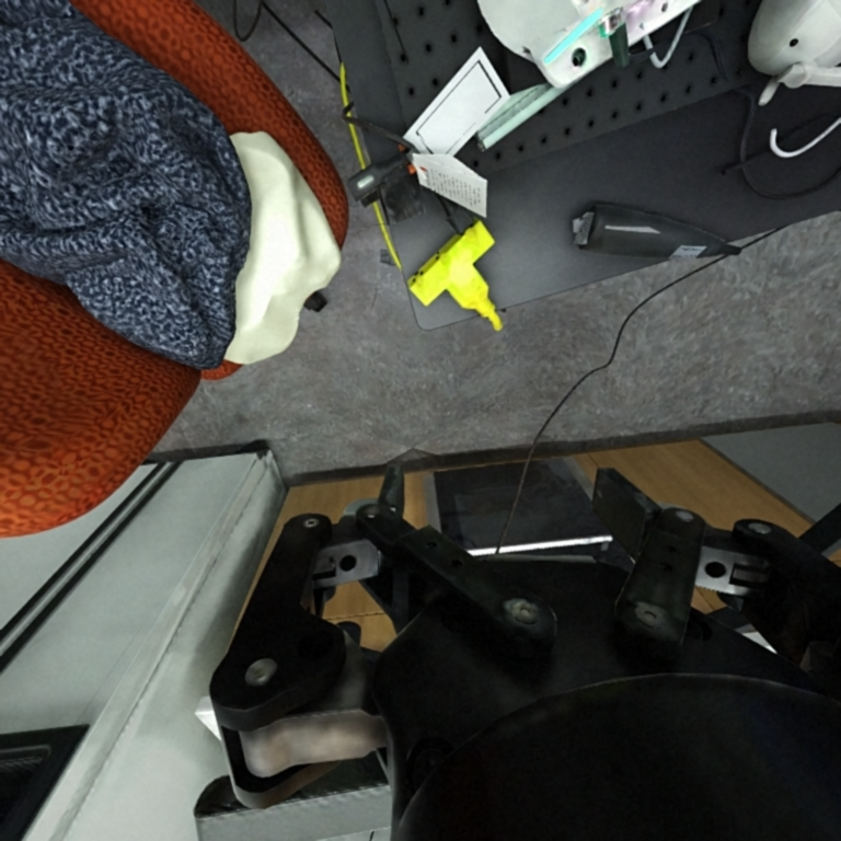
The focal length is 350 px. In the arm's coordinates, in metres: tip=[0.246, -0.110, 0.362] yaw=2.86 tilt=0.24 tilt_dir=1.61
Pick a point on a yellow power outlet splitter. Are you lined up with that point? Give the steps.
Yellow power outlet splitter: pixel (462, 248)
Spot straight below the gripper: (431, 310)
Error right in the picture ≈ 0.031 m
Error up in the picture ≈ 0.079 m
Picture right, in the arm's axes = (cos(yaw), sin(yaw)) = (cos(2.86), sin(2.86)) = (-0.961, 0.278)
Picture up, in the arm's axes = (-sin(yaw), cos(yaw)) = (-0.278, -0.961)
Move = error right × picture right + error up × picture up = 0.031 × (-0.961, 0.278) + 0.079 × (-0.278, -0.961) = (-0.052, -0.067) m
New position = tip + move = (0.246, -0.110) + (-0.052, -0.067) = (0.194, -0.177) m
Distance to move = √((-0.052)² + (-0.067)²) = 0.085 m
Lined up (within 0.02 m)? 0.085 ≥ 0.02, so no
